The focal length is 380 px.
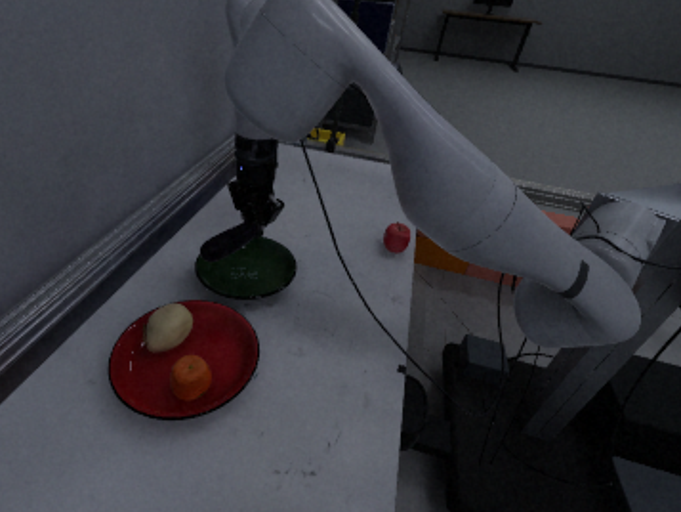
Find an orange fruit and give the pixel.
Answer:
(195, 369)

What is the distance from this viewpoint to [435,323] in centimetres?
161.4

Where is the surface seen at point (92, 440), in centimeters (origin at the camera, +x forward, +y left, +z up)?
(50.8, 36.4, -26.5)

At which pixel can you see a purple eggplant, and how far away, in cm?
[239,232], 72.3 cm

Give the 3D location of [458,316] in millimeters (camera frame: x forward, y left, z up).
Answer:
(1675, -462, -246)

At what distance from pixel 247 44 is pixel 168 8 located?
955mm

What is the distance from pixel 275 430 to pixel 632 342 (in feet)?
2.549

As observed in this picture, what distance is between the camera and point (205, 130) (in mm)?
1337

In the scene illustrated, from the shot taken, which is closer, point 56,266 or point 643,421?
point 56,266

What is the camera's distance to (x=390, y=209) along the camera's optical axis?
1194mm

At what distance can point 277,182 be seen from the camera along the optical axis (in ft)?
4.027

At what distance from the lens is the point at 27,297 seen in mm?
724

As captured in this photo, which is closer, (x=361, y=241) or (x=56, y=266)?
(x=56, y=266)

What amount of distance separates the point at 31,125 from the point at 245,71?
0.648 meters

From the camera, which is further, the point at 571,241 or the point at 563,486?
the point at 563,486

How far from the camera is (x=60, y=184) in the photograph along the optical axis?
74.7 centimetres

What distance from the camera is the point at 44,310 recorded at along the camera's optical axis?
0.713 metres

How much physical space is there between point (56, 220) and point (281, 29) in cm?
77.3

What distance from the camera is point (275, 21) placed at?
0.880 ft
